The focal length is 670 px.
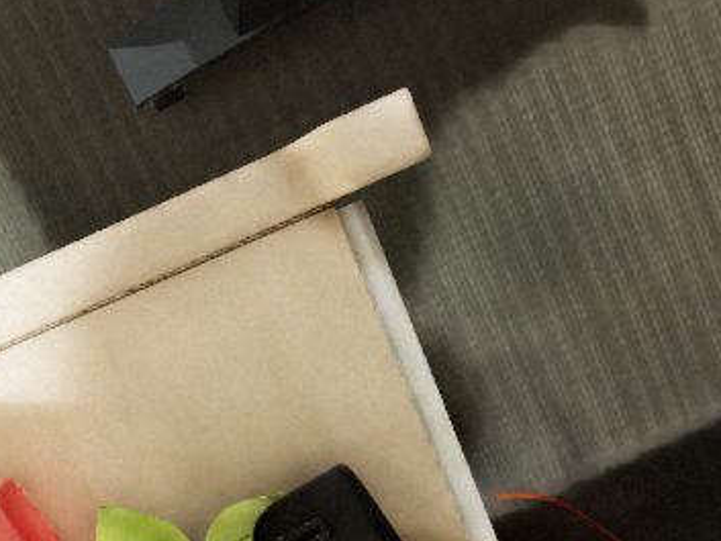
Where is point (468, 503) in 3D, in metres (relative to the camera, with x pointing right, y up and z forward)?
(0.032, -0.074, 0.214)

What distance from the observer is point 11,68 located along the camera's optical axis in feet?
2.659

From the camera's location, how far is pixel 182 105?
853 mm

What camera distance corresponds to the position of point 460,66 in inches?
36.12

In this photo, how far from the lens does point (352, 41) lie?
891mm

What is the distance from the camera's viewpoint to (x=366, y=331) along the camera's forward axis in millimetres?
202

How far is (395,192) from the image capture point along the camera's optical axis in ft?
2.980

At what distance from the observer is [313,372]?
19.9cm

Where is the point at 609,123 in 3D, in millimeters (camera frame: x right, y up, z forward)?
(301, 179, 957)

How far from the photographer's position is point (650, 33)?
961mm

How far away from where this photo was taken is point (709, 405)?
1001 mm

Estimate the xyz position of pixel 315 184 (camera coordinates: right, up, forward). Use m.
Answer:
(-0.014, 0.023, 0.189)
